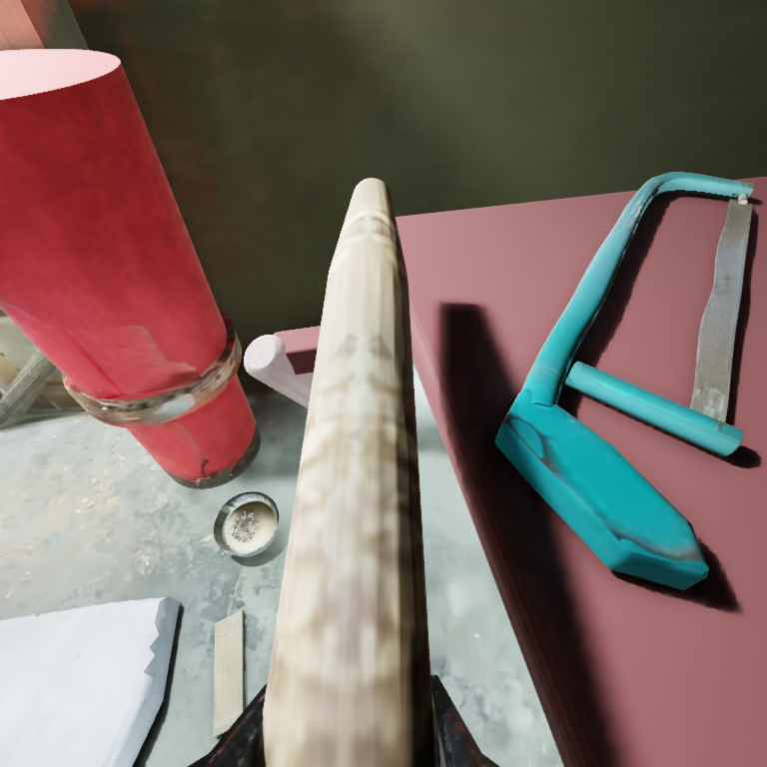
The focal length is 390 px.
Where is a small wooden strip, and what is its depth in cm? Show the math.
Position in the image: (225, 651)
Edges: (213, 672), (244, 673)
Size in pixels = sqrt((244 - 213)^2 + (673 - 672)^2) = 31 px
True size: about 4.0 cm
Depth = focal length * true size / size in pixels = 390 * 4.0 / 31 = 50.3 cm
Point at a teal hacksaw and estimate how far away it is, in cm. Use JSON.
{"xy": [637, 540], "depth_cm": 16.7}
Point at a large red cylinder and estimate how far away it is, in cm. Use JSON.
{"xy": [72, 201], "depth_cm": 31.1}
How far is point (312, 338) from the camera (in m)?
0.33
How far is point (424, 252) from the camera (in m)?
0.37
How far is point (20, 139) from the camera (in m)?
0.27
